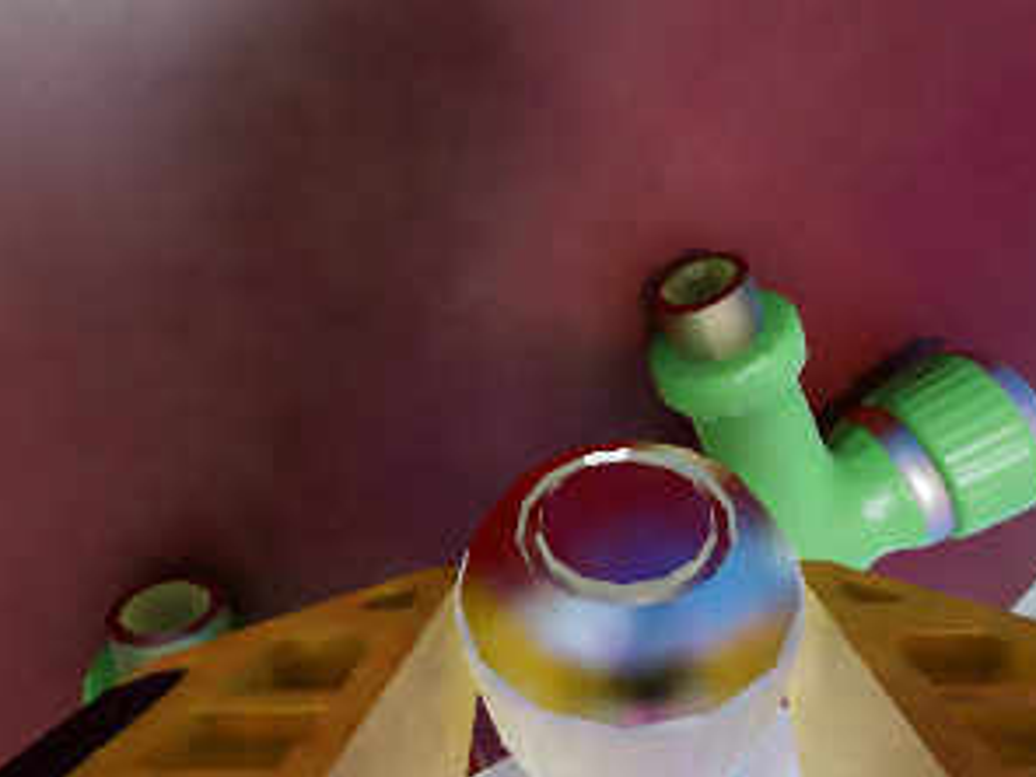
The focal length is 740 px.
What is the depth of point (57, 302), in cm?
11.0
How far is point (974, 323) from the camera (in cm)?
18.6
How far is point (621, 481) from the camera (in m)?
0.082
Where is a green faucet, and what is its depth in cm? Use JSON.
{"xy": [726, 337], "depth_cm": 12.9}
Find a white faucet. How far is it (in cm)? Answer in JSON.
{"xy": [596, 614], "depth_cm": 7.0}
